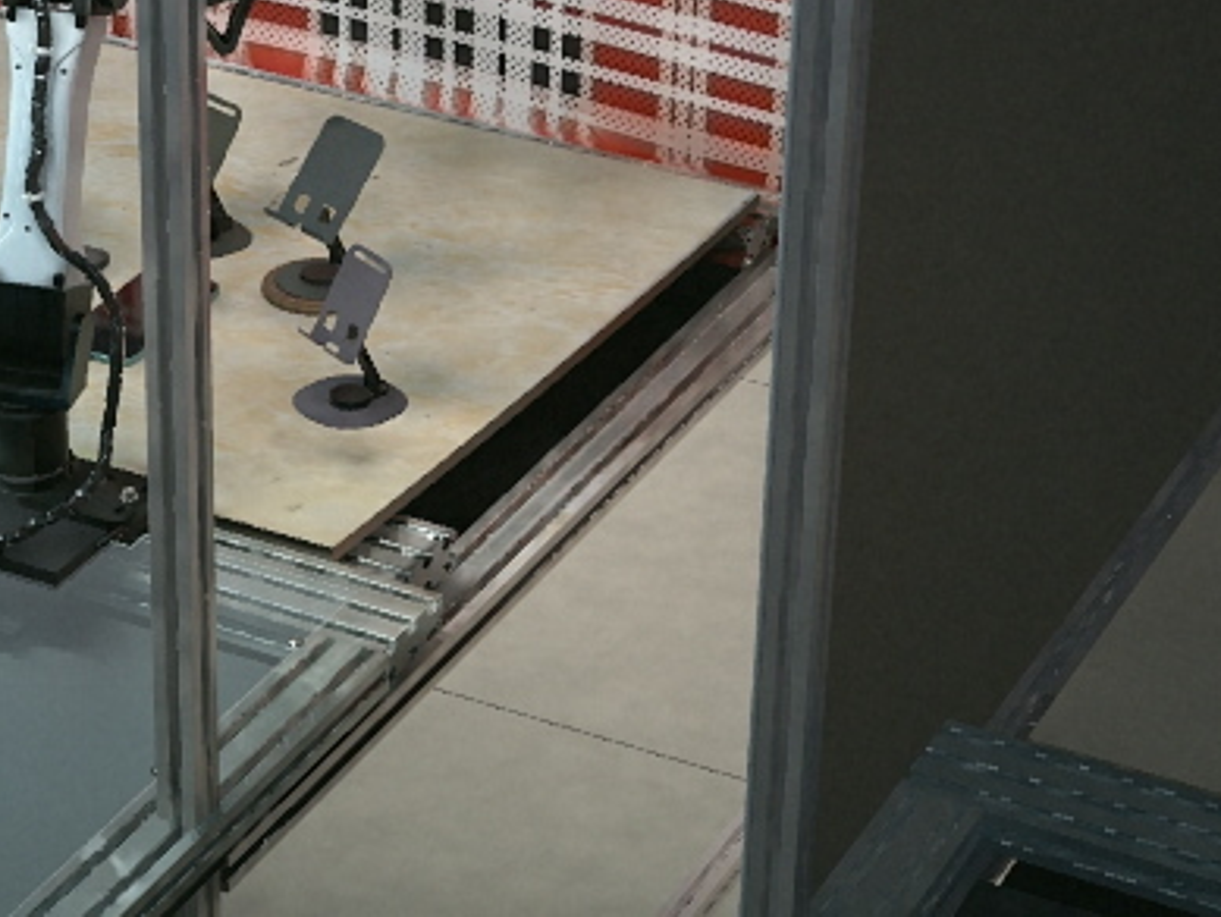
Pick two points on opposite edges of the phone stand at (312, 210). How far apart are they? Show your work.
Physical size: about 16.0 cm
Edges: (277, 307), (346, 119)
Size in the image = sqrt((346 - 277)^2 + (307 - 119)^2) = 200 px
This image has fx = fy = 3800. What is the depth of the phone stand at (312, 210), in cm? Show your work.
Depth = focal length * physical size / size in the image = 3800 * 16.0 / 200 = 304.0 cm
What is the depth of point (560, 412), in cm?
307.0
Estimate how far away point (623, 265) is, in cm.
313.2
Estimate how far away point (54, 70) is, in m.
2.676
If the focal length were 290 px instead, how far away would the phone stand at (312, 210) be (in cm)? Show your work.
Depth = focal length * physical size / size in the image = 290 * 16.0 / 200 = 23.2 cm
